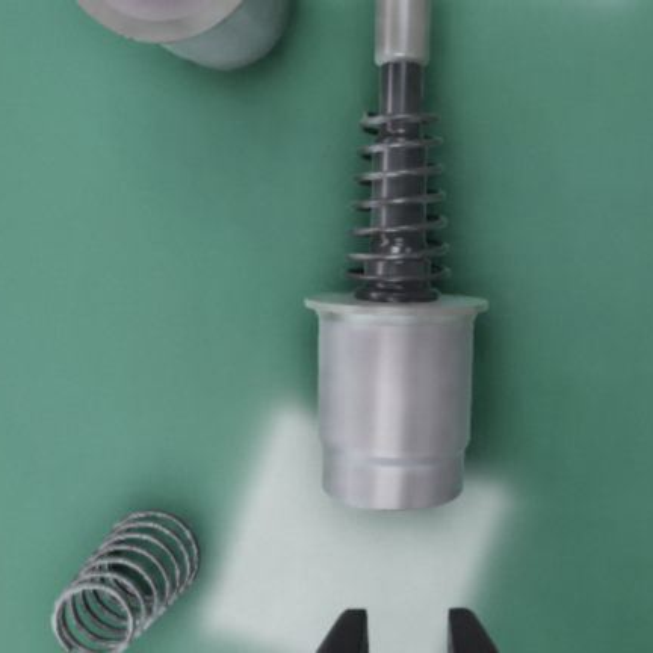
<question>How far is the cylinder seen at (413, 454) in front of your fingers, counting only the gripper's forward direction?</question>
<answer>About 0.9 in, forward only.</answer>
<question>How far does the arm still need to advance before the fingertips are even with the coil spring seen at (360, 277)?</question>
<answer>1.5 in from the fingertips.</answer>
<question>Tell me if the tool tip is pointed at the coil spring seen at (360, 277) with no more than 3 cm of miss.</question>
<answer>no</answer>
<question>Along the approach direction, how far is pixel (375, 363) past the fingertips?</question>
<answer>About 1.0 in along the axis.</answer>
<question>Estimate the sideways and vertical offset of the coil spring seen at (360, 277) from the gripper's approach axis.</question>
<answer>You'd move 0.3 in to the left and 1.6 in up.</answer>
